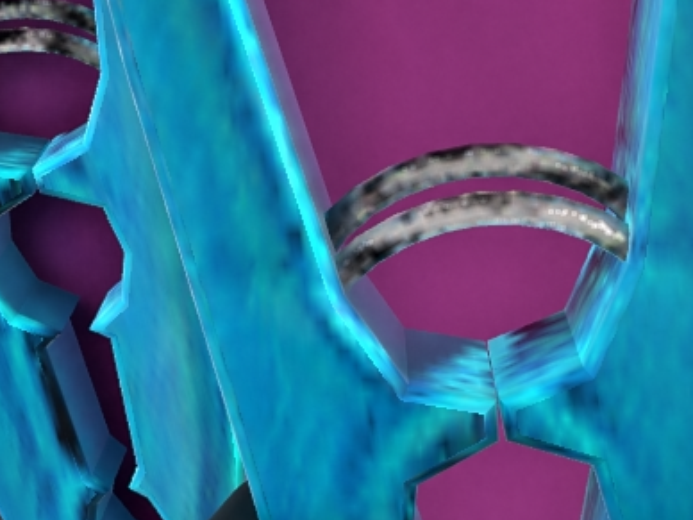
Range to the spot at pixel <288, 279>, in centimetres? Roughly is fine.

10 cm

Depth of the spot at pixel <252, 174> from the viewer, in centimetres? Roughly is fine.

10 cm

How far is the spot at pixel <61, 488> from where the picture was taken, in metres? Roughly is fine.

0.17 m

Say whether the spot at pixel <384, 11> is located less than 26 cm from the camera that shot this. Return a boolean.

True

